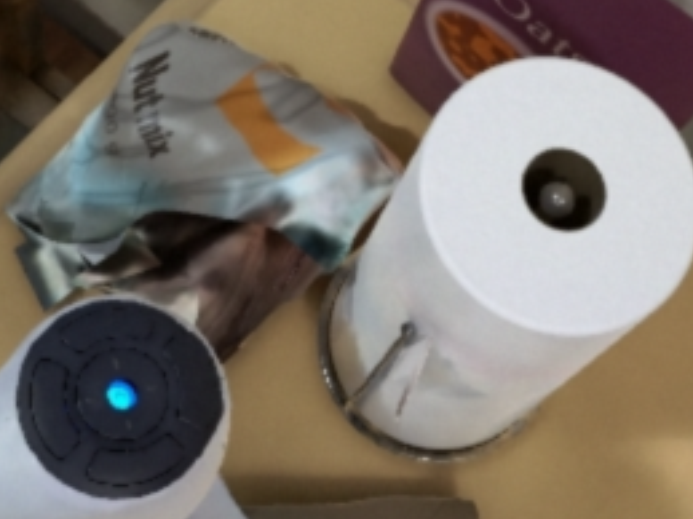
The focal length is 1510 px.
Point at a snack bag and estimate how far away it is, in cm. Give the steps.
Position in the image: (215, 143)
Opposite edges: (85, 120), (300, 296)
Size in pixels = √((300 - 85)² + (296 - 120)²) = 278 px
True size ≈ 16.6 cm
Distance from the camera = focal length × true size / size in pixels = 1510 × 16.6 / 278 = 90.2 cm
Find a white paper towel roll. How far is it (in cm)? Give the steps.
Position in the image: (520, 292)
Opposite edges: (393, 195), (633, 327)
Size in pixels = √((633 - 393)² + (327 - 195)²) = 274 px
True size ≈ 13.7 cm
Distance from the camera = focal length × true size / size in pixels = 1510 × 13.7 / 274 = 75.5 cm
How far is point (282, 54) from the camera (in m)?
1.025
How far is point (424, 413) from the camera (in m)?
0.857
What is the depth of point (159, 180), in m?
0.869
